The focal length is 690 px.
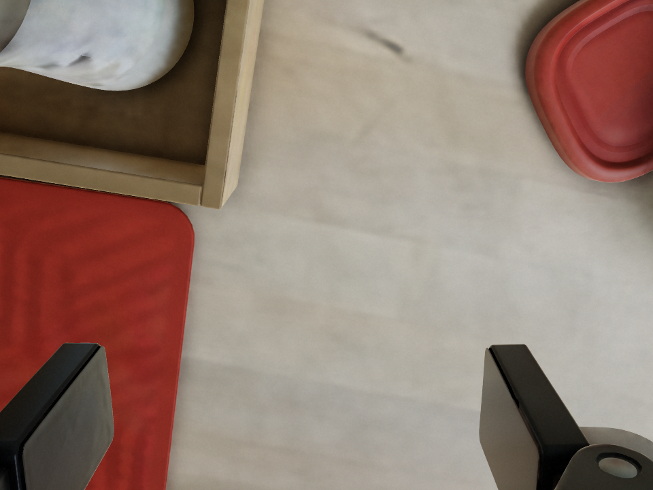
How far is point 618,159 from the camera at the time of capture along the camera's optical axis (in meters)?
0.255

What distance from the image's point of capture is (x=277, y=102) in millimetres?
259

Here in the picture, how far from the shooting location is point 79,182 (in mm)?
216

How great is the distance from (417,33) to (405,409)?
0.499ft

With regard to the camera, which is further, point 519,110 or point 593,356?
point 593,356

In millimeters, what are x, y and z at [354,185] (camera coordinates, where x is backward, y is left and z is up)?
(-267, -11, 23)

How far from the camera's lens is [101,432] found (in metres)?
0.130

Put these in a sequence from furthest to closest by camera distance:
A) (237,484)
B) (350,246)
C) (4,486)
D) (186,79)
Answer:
1. (237,484)
2. (350,246)
3. (186,79)
4. (4,486)

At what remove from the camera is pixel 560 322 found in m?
0.281

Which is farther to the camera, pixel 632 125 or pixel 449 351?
pixel 449 351

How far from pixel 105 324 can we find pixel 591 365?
0.201 metres

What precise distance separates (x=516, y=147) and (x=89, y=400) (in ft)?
0.634

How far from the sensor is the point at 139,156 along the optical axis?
0.253 m

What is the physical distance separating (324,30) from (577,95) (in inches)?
3.76

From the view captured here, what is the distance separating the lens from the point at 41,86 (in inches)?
9.87

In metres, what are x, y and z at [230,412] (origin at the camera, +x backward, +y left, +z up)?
(-0.289, 0.040, -0.071)

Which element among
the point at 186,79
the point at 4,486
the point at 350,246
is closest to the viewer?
the point at 4,486

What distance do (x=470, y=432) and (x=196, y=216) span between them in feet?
0.481

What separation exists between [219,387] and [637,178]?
18.8 cm

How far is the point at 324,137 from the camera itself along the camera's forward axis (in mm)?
262

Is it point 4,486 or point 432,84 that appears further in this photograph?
point 432,84

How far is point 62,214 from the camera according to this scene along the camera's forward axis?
26.5 cm

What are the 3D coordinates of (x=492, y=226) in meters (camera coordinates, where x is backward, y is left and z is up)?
(-0.271, -0.066, 0.007)
